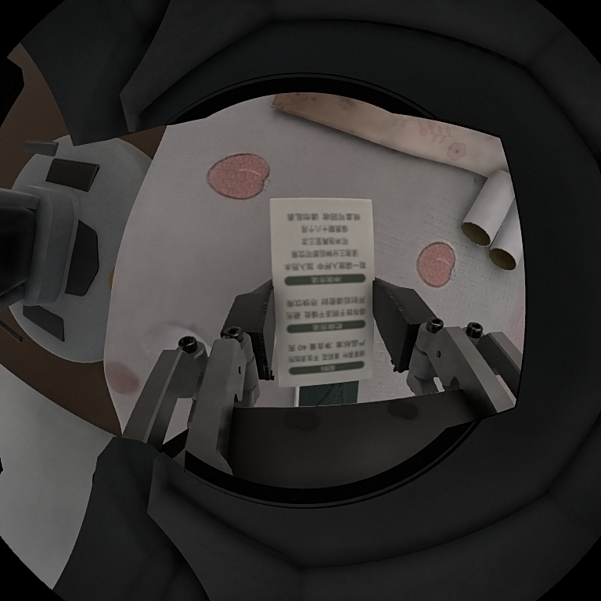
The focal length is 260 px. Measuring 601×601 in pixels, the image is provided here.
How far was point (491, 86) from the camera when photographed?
1.1 cm

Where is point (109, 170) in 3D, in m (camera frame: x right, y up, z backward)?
(-0.375, 0.255, -0.378)

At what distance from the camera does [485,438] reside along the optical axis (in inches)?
0.48

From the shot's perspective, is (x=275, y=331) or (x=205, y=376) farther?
(x=275, y=331)

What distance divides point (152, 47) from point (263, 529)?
0.099ft

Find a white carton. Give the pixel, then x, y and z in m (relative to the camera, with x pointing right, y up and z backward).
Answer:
(338,232), at (0.017, 0.030, -0.113)

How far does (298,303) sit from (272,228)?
3.4 centimetres

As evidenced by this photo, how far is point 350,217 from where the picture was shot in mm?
113

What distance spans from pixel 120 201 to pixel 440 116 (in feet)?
1.777

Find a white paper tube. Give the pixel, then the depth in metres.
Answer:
(484, 222), 0.240 metres

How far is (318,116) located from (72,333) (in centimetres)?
60.8

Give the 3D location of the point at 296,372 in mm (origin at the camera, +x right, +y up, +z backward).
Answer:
(-2, -34, -121)

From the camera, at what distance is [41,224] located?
30.6 cm

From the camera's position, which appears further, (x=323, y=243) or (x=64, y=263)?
(x=64, y=263)

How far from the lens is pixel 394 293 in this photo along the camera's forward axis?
0.098 meters

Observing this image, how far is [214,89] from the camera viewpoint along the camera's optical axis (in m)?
0.012

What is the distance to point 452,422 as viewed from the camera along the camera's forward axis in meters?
0.041

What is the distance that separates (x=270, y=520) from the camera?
13 mm

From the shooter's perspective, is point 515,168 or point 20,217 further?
point 20,217
